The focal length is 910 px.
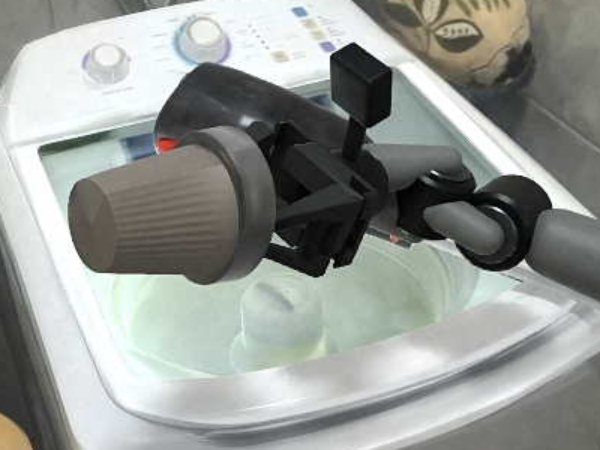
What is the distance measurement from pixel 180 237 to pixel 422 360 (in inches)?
12.40

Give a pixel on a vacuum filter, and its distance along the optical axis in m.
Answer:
(134,227), 0.525 m

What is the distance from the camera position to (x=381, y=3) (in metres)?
1.204

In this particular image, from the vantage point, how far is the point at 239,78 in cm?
91.3

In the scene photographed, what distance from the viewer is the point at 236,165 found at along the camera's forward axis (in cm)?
55.8

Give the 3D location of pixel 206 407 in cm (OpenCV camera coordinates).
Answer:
(-7.7, 15.0, 73.8)

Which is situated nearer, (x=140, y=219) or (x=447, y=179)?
(x=140, y=219)

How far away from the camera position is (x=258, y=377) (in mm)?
763

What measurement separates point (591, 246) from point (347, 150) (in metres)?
0.190

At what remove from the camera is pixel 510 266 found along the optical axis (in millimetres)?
703

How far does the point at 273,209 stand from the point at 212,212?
0.041 metres

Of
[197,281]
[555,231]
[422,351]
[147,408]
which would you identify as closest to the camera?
[197,281]

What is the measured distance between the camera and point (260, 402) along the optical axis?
0.742 m

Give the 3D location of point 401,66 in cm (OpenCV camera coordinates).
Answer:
(12.4, -19.4, 115.3)

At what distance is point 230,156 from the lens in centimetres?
56.1

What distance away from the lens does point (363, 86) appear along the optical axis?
604 mm

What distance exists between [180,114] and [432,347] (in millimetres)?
329

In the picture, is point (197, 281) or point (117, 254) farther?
point (197, 281)
